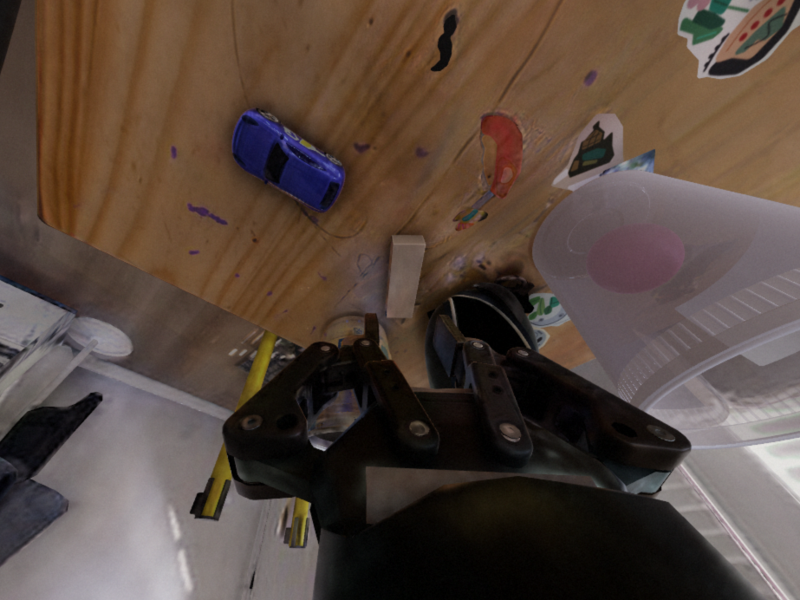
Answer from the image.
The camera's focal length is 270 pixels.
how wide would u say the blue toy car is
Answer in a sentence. The blue toy car has a width of 3.3 centimetres.
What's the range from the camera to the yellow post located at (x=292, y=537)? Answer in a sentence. The distance between the camera and the yellow post located at (x=292, y=537) comes out to 109.9 centimetres.
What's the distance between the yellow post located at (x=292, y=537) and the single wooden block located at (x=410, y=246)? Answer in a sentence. The estimated distance from the single wooden block located at (x=410, y=246) to the yellow post located at (x=292, y=537) is 134.5 centimetres.
